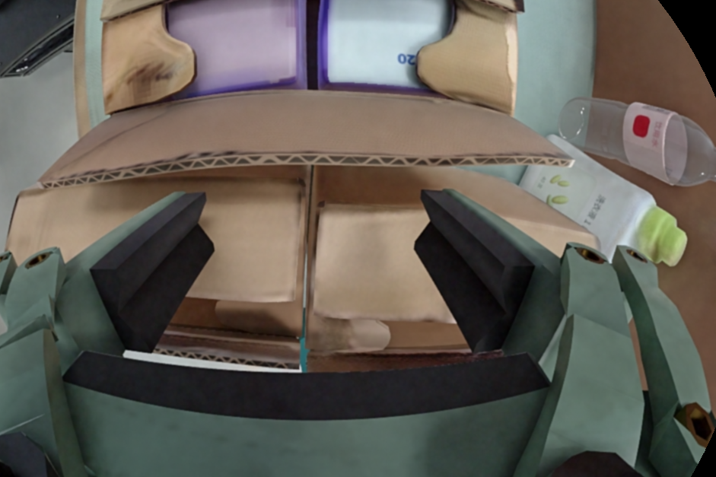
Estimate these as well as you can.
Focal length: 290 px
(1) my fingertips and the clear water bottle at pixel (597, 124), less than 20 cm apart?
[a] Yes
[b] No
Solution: b
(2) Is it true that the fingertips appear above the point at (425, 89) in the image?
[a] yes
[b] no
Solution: b
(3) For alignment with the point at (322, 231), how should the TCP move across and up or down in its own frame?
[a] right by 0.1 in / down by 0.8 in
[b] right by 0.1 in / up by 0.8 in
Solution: a
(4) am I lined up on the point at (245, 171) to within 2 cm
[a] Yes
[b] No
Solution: b
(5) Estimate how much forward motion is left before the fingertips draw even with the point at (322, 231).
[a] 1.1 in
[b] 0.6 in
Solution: a
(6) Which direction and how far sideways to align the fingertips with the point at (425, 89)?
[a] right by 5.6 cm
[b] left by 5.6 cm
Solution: a
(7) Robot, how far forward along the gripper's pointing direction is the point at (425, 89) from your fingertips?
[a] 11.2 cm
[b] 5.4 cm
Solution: b
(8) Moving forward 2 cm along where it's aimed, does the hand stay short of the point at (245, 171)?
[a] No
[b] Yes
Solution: b
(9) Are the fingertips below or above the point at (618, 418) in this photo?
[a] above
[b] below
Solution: a
